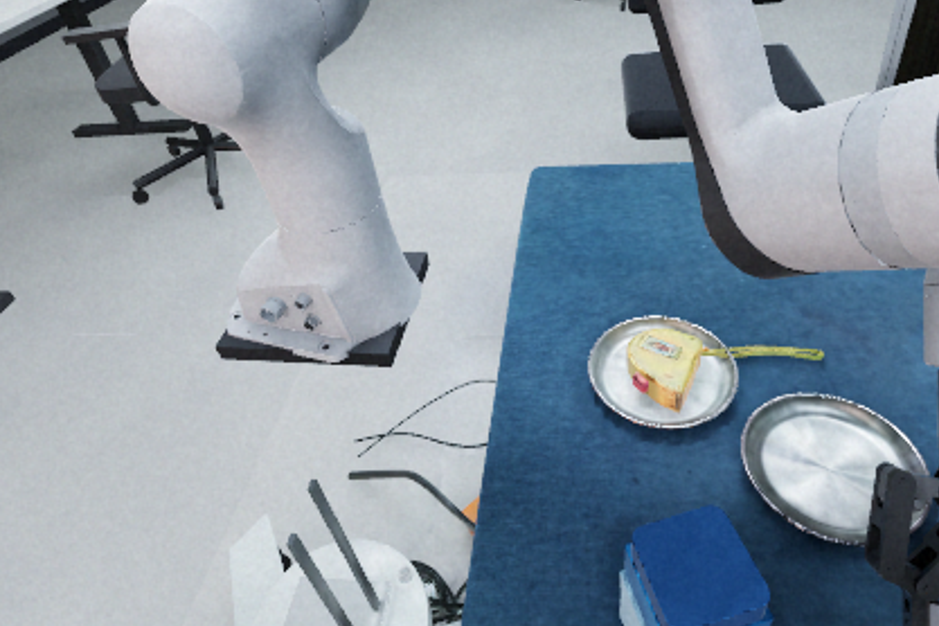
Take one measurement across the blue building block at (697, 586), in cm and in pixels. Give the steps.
True span ≈ 7.4 cm
Edges: (639, 610), (754, 564)
Apparent span = √((754 − 639)² + (610 − 564)²) = 124 px
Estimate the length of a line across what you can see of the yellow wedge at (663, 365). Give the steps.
True span ≈ 7.4 cm
Edges: (641, 392), (689, 335)
Apparent span = √((689 − 641)² + (392 − 335)²) = 75 px
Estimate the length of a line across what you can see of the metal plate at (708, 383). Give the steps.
True span ≈ 14.1 cm
Edges: (587, 371), (738, 371)
Apparent span = 738 − 587 = 151 px
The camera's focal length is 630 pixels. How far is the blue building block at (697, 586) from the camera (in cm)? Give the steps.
Distance from the camera = focal length × true span ÷ apparent span = 630 × 7.4 ÷ 124 = 37.6 cm
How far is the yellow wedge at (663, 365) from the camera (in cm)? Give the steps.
Distance from the camera = focal length × true span ÷ apparent span = 630 × 7.4 ÷ 75 = 62.2 cm
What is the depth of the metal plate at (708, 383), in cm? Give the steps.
Distance from the camera = focal length × true span ÷ apparent span = 630 × 14.1 ÷ 151 = 58.8 cm
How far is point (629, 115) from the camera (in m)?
1.459
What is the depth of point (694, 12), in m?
0.349
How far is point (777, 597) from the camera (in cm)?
45.1
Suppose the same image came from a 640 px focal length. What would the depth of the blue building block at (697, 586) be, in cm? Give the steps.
Distance from the camera = focal length × true span ÷ apparent span = 640 × 7.4 ÷ 124 = 38.2 cm
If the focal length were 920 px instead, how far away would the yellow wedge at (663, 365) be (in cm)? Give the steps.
Distance from the camera = focal length × true span ÷ apparent span = 920 × 7.4 ÷ 75 = 90.8 cm
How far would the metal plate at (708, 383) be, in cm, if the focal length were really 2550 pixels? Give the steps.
Distance from the camera = focal length × true span ÷ apparent span = 2550 × 14.1 ÷ 151 = 238.1 cm
